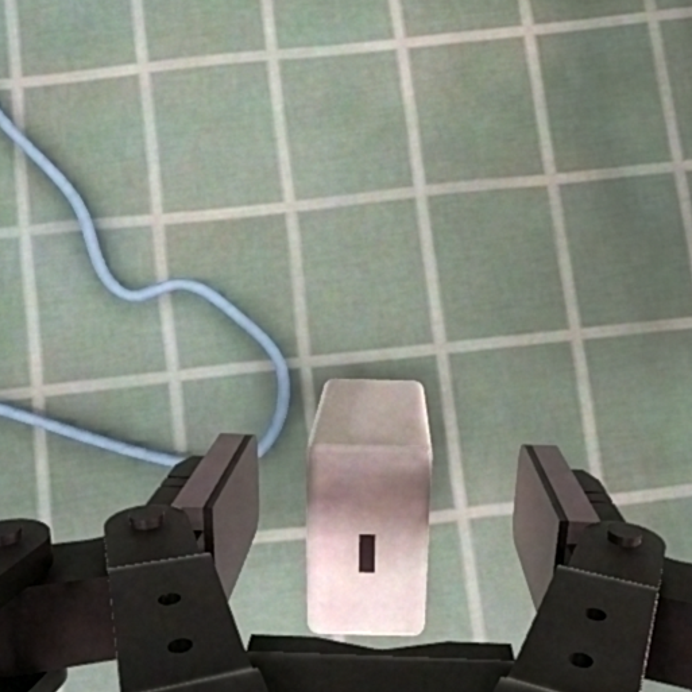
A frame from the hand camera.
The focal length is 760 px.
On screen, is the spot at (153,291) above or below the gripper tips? Above.
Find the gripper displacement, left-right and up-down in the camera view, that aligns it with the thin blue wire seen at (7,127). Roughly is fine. 11 centimeters left, 7 centimeters up.
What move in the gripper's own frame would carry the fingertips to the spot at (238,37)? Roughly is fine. 5 centimeters left, 10 centimeters up, 11 centimeters forward.
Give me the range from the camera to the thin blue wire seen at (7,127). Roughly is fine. 22 centimeters.
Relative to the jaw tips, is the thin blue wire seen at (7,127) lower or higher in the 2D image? Higher.
